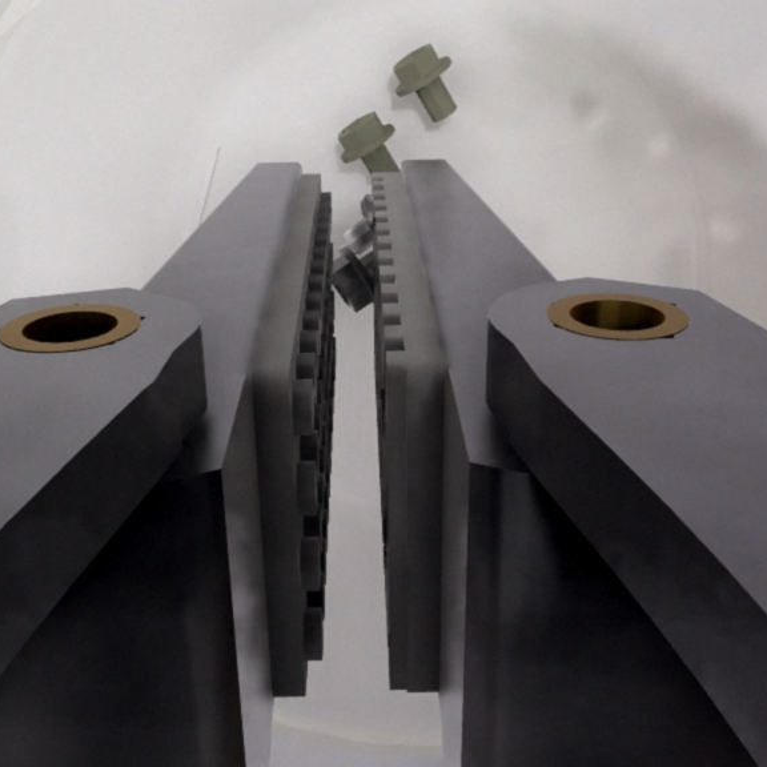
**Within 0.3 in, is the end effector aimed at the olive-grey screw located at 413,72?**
No

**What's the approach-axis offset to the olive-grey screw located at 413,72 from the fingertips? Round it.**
1 in

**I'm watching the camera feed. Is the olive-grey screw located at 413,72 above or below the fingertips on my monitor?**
Above

